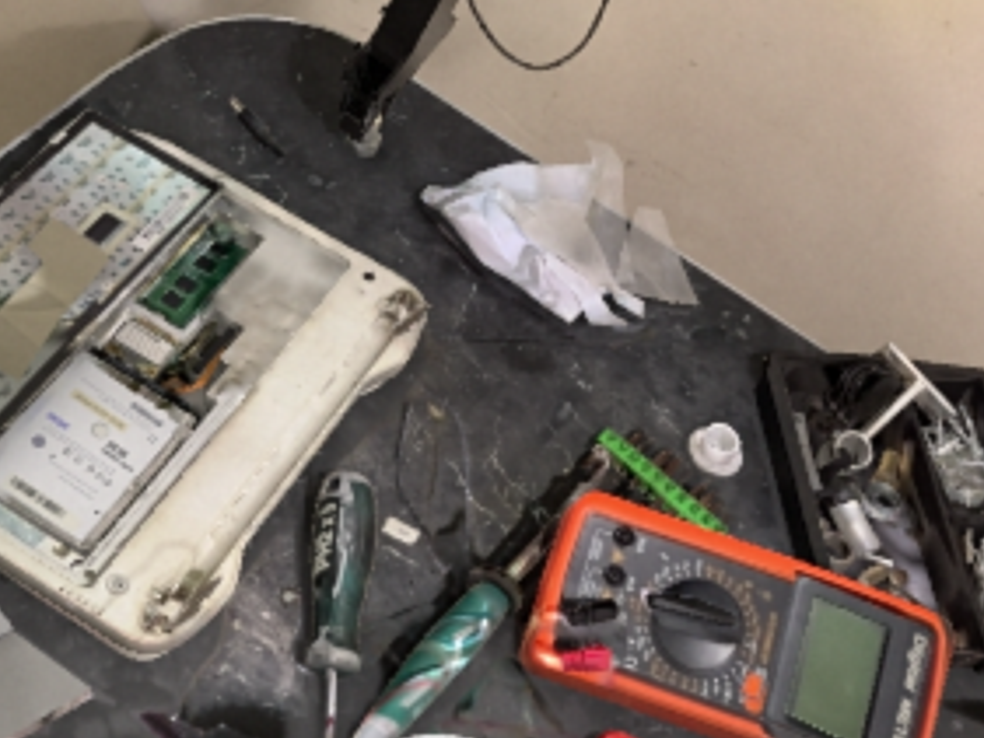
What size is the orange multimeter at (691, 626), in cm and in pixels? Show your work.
Real size ≈ 19.9 cm
Edge pixels: (543, 572), (934, 716)
Apparent size = √((934 − 543)² + (716 − 572)²) = 417 px
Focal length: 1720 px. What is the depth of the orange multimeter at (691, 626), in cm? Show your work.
Distance = focal length × real size ÷ apparent size = 1720 × 19.9 ÷ 417 = 82.1 cm
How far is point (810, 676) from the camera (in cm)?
82.5
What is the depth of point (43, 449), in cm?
84.4
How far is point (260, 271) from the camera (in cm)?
94.4
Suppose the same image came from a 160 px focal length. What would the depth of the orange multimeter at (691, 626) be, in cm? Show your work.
Distance = focal length × real size ÷ apparent size = 160 × 19.9 ÷ 417 = 7.6 cm
